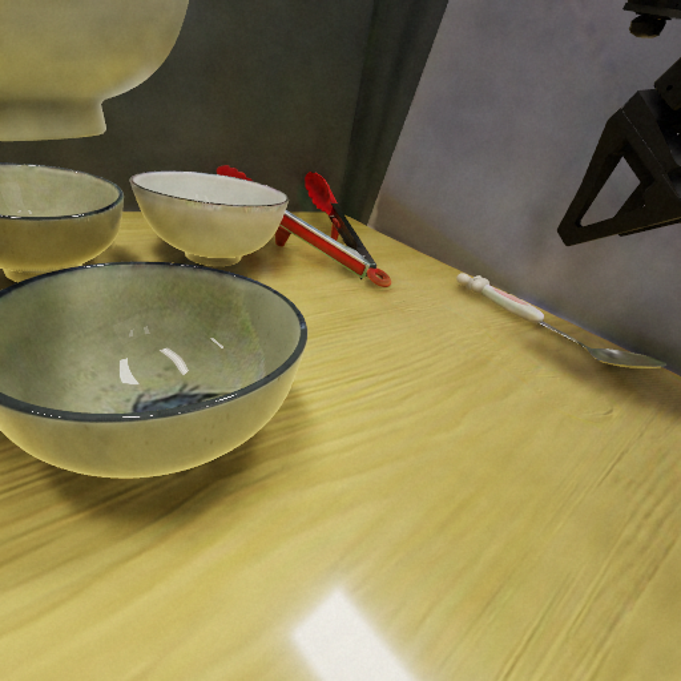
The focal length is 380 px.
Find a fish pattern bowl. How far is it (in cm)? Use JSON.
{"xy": [107, 363], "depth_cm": 17.7}
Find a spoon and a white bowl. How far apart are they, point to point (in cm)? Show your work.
Spoon: at (496, 294), depth ~ 37.9 cm
White bowl: at (216, 216), depth ~ 28.7 cm
Offset in the image plane ~ 25.5 cm
Depth offset = 37.9 - 28.7 = 9.2 cm
Straight-line distance = sqrt(offset in the image plane**2 + depth offset**2) = sqrt(25.5**2 + 9.2**2) = 27.1 cm
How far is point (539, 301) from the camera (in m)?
0.403
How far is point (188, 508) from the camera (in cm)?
14.7
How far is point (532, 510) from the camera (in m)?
0.175
